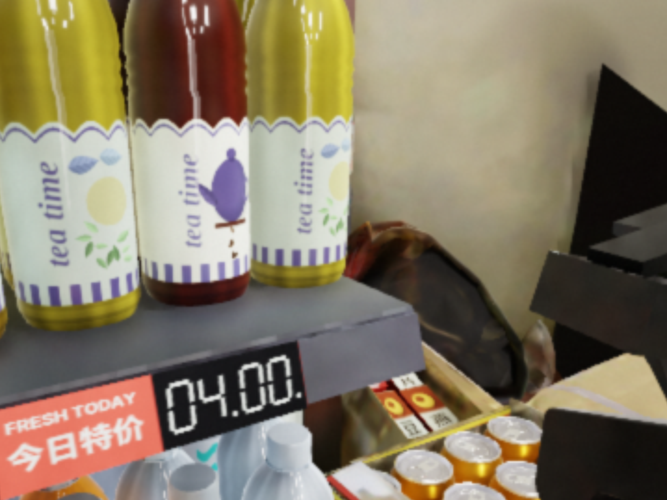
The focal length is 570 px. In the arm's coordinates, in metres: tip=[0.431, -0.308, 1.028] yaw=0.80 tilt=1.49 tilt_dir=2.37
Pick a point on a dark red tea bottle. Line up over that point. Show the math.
Dark red tea bottle: at (186, 142)
Going straight down, the gripper lands: below the image
Offset right in the image ≈ -0.038 m
Offset up in the image ≈ 0.206 m
Image right, in the arm's axes = (cos(yaw), sin(yaw)) = (cos(0.80), sin(0.80)) = (0.697, 0.717)
Image up, in the arm's axes = (-sin(yaw), cos(yaw)) = (-0.717, 0.697)
Move = offset right · image right + offset up · image up = -0.038 · (0.697, 0.717) + 0.206 · (-0.717, 0.697) = (-0.174, 0.116) m
Goal = tip + move = (0.431, -0.308) + (-0.174, 0.116) = (0.257, -0.192) m
Distance to move = √((-0.174)² + 0.116²) = 0.209 m
Already lined up (within 0.02 m)? 0.209 ≥ 0.02, so no
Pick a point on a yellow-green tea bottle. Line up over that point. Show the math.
Yellow-green tea bottle: at (56, 222)
Going straight down, the gripper lands: below the image
Offset right in the image ≈ -0.092 m
Offset up in the image ≈ 0.171 m
Image right, in the arm's axes = (cos(yaw), sin(yaw)) = (cos(0.80), sin(0.80)) = (0.697, 0.717)
Image up, in the arm's axes = (-sin(yaw), cos(yaw)) = (-0.717, 0.697)
Move = offset right · image right + offset up · image up = -0.092 · (0.697, 0.717) + 0.171 · (-0.717, 0.697) = (-0.187, 0.053) m
Goal = tip + move = (0.431, -0.308) + (-0.187, 0.053) = (0.244, -0.255) m
Distance to move = √((-0.187)² + 0.053²) = 0.194 m
Already lined up (within 0.02 m)? 0.194 ≥ 0.02, so no
